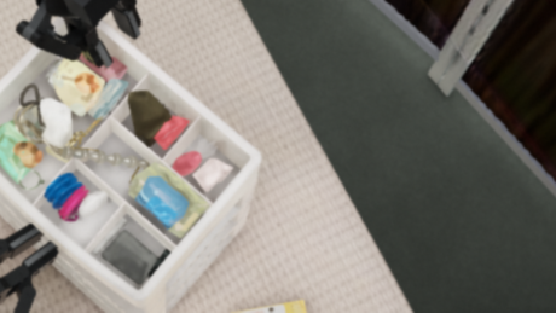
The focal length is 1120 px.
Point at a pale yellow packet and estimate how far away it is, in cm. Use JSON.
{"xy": [68, 76], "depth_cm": 95.5}
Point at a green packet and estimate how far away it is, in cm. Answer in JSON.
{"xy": [21, 157], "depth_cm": 94.1}
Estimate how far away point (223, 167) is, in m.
0.922
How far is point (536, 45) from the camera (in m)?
1.582
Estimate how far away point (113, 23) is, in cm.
121.3
